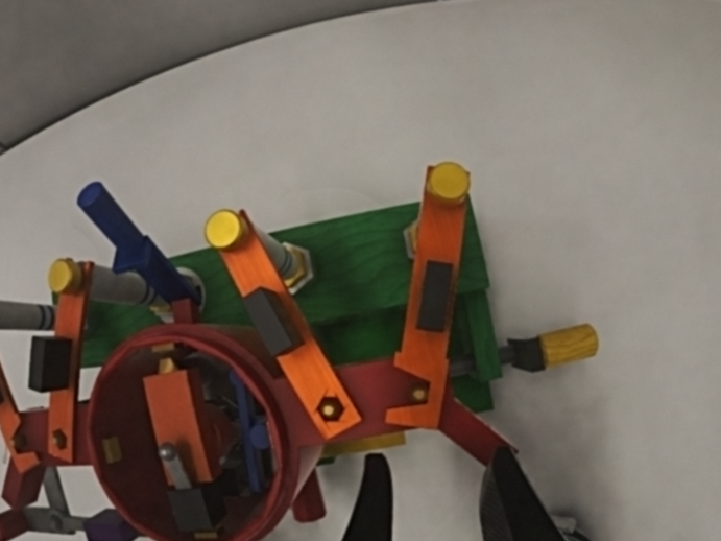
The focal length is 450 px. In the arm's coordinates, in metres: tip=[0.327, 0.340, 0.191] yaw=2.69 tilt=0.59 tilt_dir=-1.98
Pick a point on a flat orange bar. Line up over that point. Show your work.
Flat orange bar: pixel (62, 371)
Going straight down, the gripper lands at: (415, 396)
Error right in the image ≈ -0.125 m
Error up in the image ≈ 0.024 m
Image right, in the arm's axes = (cos(yaw), sin(yaw)) = (cos(2.69), sin(2.69)) = (-0.900, 0.436)
Image up, in the arm's axes = (-sin(yaw), cos(yaw)) = (-0.436, -0.900)
Move = error right × image right + error up × image up = -0.125 × (-0.900, 0.436) + 0.024 × (-0.436, -0.900) = (0.102, -0.076) m
Target = tip + move = (0.327, 0.340) + (0.102, -0.076) = (0.429, 0.264) m
Length of the move = √(0.102² + (-0.076)²) = 0.127 m
Lined up before the move (within 0.02 m)? 0.127 ≥ 0.02, so no
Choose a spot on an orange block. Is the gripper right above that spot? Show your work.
Orange block: pixel (184, 427)
Going straight down, the gripper lands at: (415, 396)
Error right in the image ≈ -0.078 m
Error up in the image ≈ 0.008 m (as if seen from straight overhead; perspective puts the point's pixel below the landing spot)
Image right, in the arm's axes = (cos(yaw), sin(yaw)) = (cos(2.69), sin(2.69)) = (-0.900, 0.436)
Image up, in the arm's axes = (-sin(yaw), cos(yaw)) = (-0.436, -0.900)
Move = error right × image right + error up × image up = -0.078 × (-0.900, 0.436) + 0.008 × (-0.436, -0.900) = (0.067, -0.041) m
Target = tip + move = (0.327, 0.340) + (0.067, -0.041) = (0.394, 0.299) m
Length of the move = √(0.067² + (-0.041)²) = 0.079 m
Lined up (within 0.02 m)? 0.079 ≥ 0.02, so no
